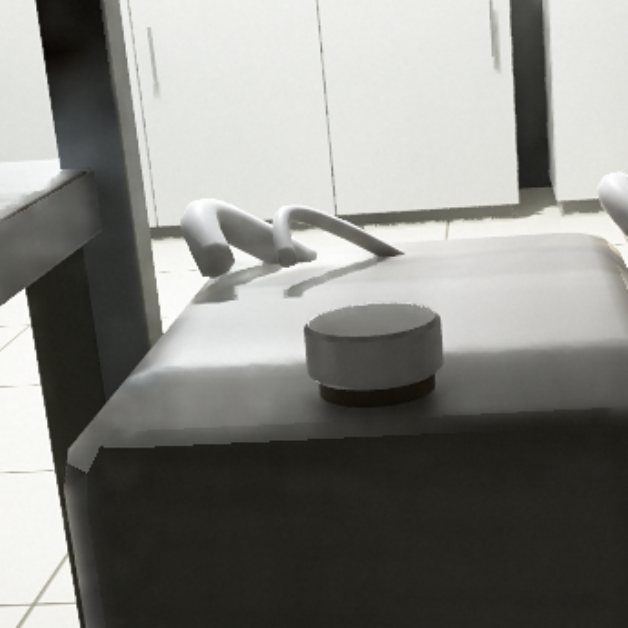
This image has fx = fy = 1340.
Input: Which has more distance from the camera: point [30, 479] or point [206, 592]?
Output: point [30, 479]
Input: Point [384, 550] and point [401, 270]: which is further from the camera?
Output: point [401, 270]
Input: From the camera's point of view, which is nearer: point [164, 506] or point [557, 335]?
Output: point [164, 506]
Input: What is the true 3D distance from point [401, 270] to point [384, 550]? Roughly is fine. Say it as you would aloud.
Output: twenty-eight centimetres
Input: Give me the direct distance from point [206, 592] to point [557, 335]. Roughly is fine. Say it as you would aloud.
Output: twenty centimetres
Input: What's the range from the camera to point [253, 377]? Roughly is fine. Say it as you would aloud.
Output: fifty-eight centimetres
